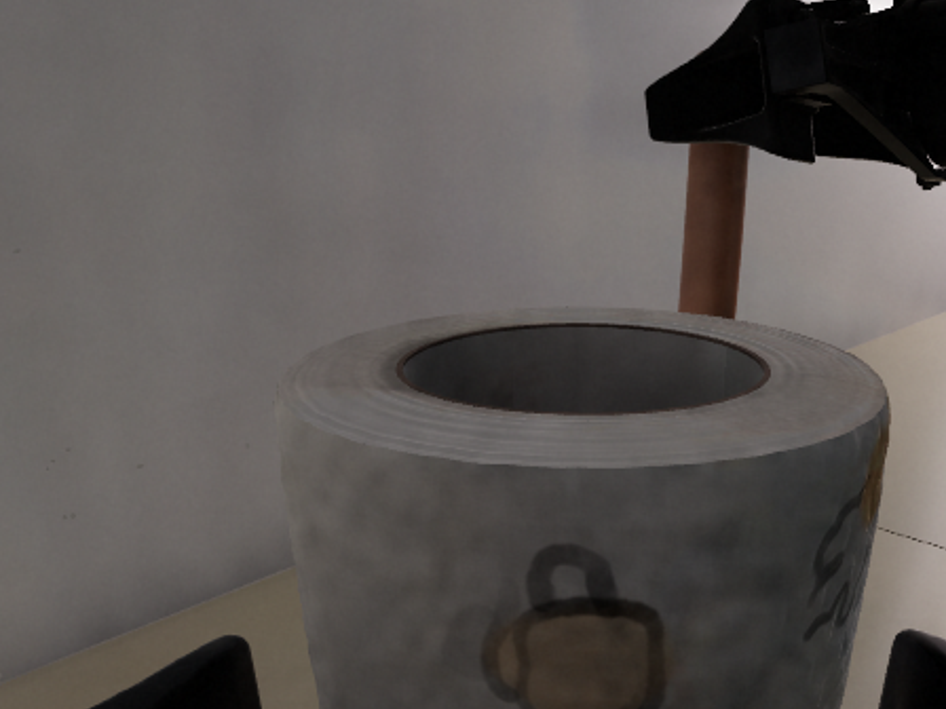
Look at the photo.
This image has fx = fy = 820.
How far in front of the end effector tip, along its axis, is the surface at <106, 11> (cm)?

30 cm.

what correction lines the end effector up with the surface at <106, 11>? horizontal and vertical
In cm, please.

Left 25 cm, up 21 cm.

